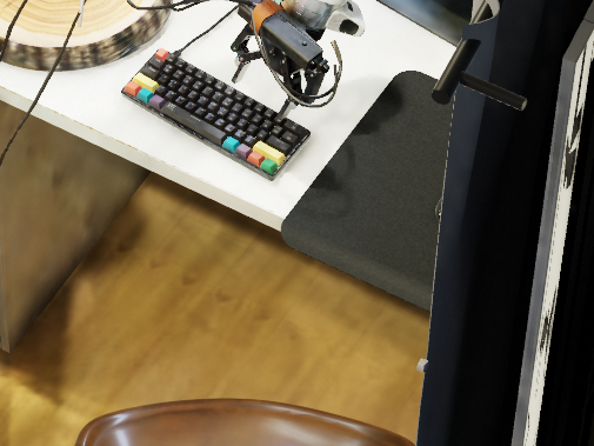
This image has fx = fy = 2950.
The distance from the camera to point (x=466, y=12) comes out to 4.73m.
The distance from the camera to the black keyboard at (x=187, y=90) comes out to 4.59m.
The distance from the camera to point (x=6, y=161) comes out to 4.86m.
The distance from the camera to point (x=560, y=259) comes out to 3.02m.
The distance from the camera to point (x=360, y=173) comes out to 4.52m.
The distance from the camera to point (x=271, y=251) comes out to 5.38m.
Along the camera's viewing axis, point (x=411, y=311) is 5.30m out.
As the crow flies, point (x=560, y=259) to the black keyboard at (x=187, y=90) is 1.64m.
